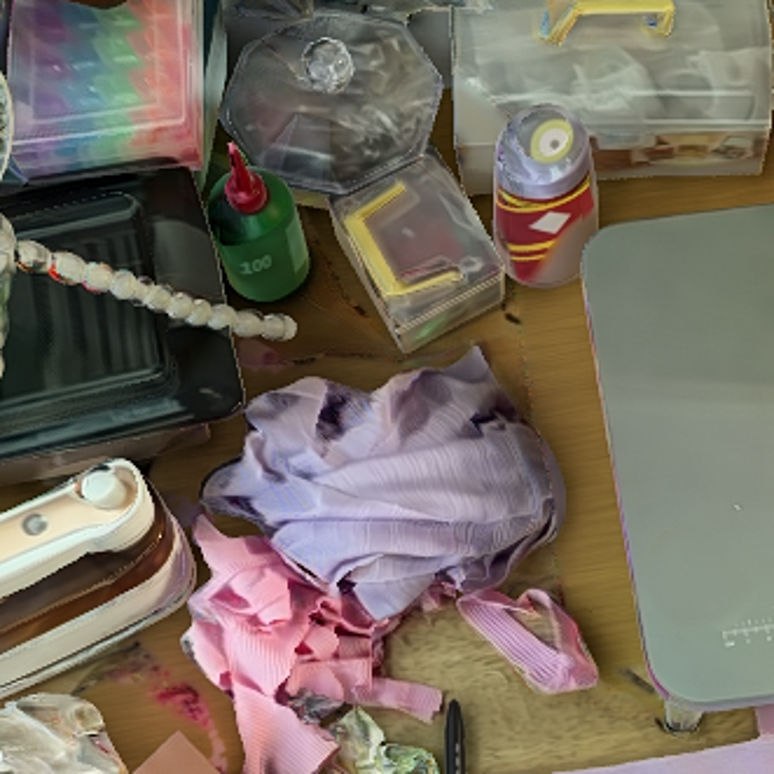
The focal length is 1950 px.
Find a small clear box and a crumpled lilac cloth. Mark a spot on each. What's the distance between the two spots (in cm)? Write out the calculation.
Small clear box: at (436, 246), depth ≈ 105.7 cm
Crumpled lilac cloth: at (452, 517), depth ≈ 97.5 cm
Difference across the image ≈ 13.8 cm
Depth difference = 105.7 - 97.5 = 8.2 cm
Straight-line distance = sqrt(difference across the image^2 + depth difference^2) = sqrt(13.8^2 + 8.2^2) = 16.1 cm
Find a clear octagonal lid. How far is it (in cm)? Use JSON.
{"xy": [351, 111], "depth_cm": 106.9}
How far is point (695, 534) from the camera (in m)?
0.933
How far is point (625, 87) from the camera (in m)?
1.094
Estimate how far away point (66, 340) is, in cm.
97.7
